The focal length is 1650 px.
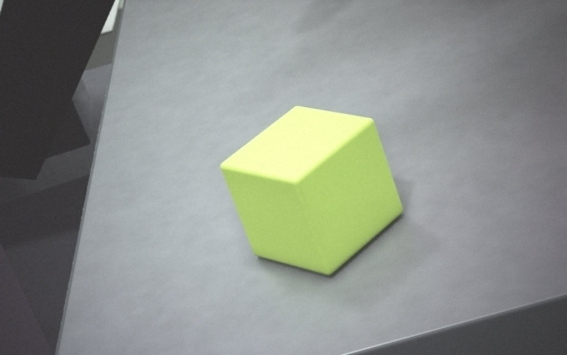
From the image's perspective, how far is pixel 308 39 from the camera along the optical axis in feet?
1.84

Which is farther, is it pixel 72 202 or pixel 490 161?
pixel 72 202

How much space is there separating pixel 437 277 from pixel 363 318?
0.02 m

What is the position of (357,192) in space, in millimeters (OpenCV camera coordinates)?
(19, 4, 426)

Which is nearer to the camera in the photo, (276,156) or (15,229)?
(276,156)

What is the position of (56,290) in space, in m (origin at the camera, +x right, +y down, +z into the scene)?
(-0.139, 0.069, 1.009)

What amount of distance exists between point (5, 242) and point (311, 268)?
23.19 inches

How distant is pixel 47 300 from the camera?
39.81 inches

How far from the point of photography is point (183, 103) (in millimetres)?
547

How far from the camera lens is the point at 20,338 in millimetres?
1964

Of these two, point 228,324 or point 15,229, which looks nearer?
point 228,324

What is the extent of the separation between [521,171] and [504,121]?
0.099ft

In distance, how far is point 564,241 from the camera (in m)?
0.41

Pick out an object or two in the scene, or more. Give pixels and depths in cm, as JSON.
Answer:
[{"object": "green cube", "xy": [337, 204], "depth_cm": 42.2}]

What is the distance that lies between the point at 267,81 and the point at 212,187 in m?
0.07

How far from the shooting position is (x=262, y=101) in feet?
1.74

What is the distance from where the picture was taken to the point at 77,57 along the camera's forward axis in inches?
28.40

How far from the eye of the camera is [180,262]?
45.7cm
